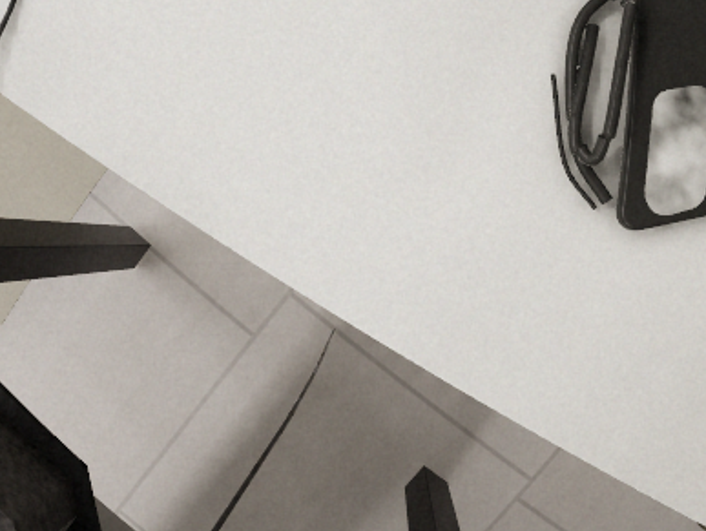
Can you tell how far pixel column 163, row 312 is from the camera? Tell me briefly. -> I'd say 101.0 centimetres.
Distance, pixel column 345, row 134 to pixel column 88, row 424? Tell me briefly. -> It's about 93.9 centimetres.
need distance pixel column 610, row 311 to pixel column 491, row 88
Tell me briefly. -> Estimated: 11.1 centimetres.
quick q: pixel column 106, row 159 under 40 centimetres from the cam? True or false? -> true
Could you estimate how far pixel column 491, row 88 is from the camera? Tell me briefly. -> Its depth is about 26.7 centimetres.
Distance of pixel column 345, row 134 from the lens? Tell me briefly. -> Maybe 27.1 centimetres.
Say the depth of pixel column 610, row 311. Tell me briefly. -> Estimated at 26.9 centimetres.
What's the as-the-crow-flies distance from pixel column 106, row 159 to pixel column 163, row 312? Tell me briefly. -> The distance is about 76.9 centimetres.
